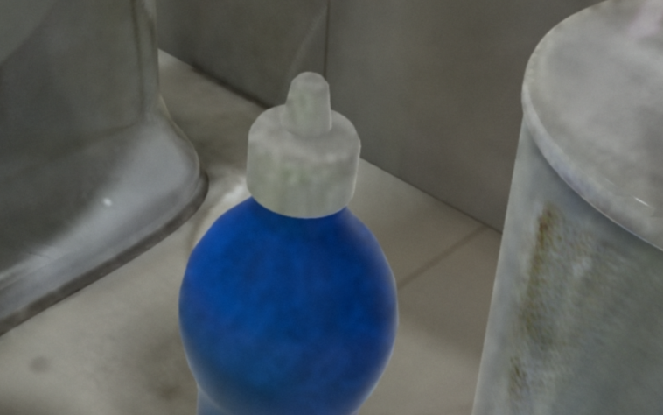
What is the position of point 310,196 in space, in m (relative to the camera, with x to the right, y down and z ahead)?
(-0.006, -0.003, 0.285)

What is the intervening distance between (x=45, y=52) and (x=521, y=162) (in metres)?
0.318

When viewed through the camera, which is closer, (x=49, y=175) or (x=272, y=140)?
(x=272, y=140)

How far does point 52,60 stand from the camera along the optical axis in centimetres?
62.0

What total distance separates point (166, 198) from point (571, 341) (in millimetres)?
351

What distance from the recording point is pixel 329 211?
290mm

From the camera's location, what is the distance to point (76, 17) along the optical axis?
0.618m

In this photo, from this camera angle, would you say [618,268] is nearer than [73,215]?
Yes

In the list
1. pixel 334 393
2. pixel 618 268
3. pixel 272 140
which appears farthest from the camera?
pixel 618 268

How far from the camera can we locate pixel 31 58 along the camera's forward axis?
2.001 ft

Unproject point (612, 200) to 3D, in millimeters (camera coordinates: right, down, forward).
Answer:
(92, -2, 356)

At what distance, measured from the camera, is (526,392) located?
17.29 inches

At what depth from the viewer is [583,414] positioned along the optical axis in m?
0.410

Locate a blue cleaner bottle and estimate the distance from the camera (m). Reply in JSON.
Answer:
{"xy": [266, 279], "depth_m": 0.297}

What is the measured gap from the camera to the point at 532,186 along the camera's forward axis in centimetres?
40.7

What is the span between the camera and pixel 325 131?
28.4 cm

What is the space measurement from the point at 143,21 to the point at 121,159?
0.090m

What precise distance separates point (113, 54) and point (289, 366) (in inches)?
15.57
